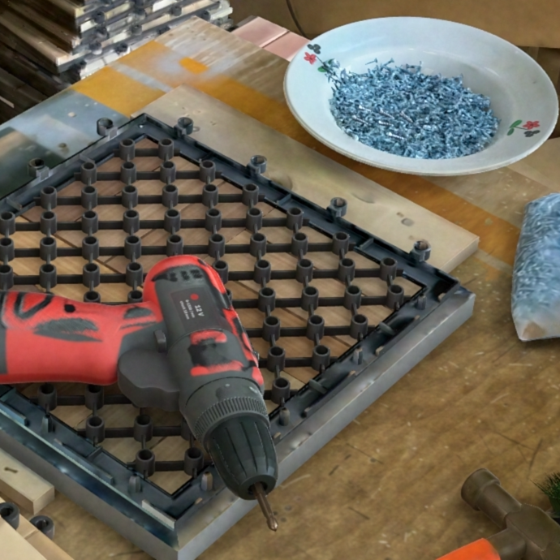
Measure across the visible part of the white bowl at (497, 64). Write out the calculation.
True size ≈ 21.6 cm
Opposite edges: (284, 79), (558, 113)
Apparent size = √((558 − 284)² + (113 − 79)²) = 276 px
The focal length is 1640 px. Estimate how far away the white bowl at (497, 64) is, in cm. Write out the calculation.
Distance = focal length × true size ÷ apparent size = 1640 × 21.6 ÷ 276 = 128.3 cm
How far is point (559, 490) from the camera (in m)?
0.983
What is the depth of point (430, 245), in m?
1.142
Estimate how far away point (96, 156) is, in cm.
122.3
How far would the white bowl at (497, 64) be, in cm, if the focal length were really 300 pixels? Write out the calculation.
Distance = focal length × true size ÷ apparent size = 300 × 21.6 ÷ 276 = 23.5 cm
